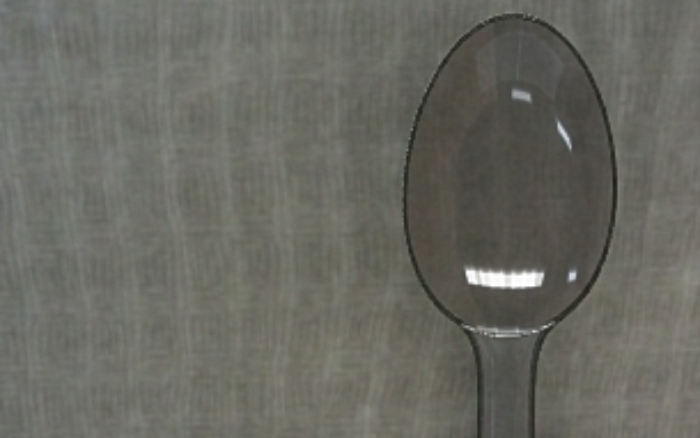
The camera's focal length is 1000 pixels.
[request] How far is point (313, 285) from where the picture was taken?
A. 28 inches
B. 13 inches
C. 6 inches
[reply] C. 6 inches
[request] When you look at this photo, can you tell me which of the two, point (439, 72) or point (79, 386), is positioned farther away from the camera that took it?
A. point (439, 72)
B. point (79, 386)
[reply] B. point (79, 386)
[request] How far is point (79, 386) from point (255, 159)?
A. 1 inch
B. 2 inches
C. 4 inches
D. 8 inches
[reply] B. 2 inches
[request] I'm checking: the clear spoon at (483, 141) further than 3 inches from the camera?
A. No
B. Yes
[reply] B. Yes
[request] does point (255, 159) exceed 9 inches in distance from the camera
A. No
B. Yes
[reply] A. No
[request] So how far away from us is point (671, 361) in this picture?
A. 2 inches
B. 1 inch
C. 3 inches
D. 6 inches
[reply] D. 6 inches
[request] More than 3 inches between the camera and point (384, 237)?
A. Yes
B. No
[reply] A. Yes
[request] What is the distance between the camera and point (685, 317)?
A. 6 inches
B. 3 inches
[reply] A. 6 inches
